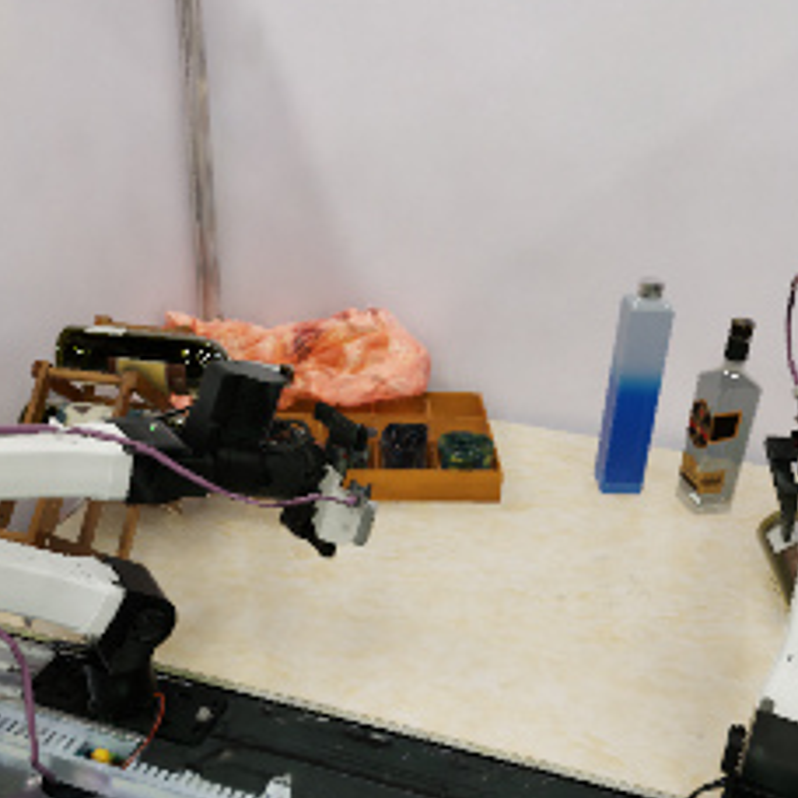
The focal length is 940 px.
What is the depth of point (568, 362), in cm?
149.4
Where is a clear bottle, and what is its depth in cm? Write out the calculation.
Position in the image: (705, 484)
Endpoints: (703, 514), (738, 340)
Size in the image = √((738 − 703)² + (514 − 340)²) = 177 px
True size ≈ 25.0 cm
Depth = focal length × true size / size in the image = 940 × 25.0 / 177 = 132.8 cm
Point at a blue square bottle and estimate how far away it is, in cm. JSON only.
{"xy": [628, 418], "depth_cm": 129.3}
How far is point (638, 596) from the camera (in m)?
1.15
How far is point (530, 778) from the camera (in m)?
0.89
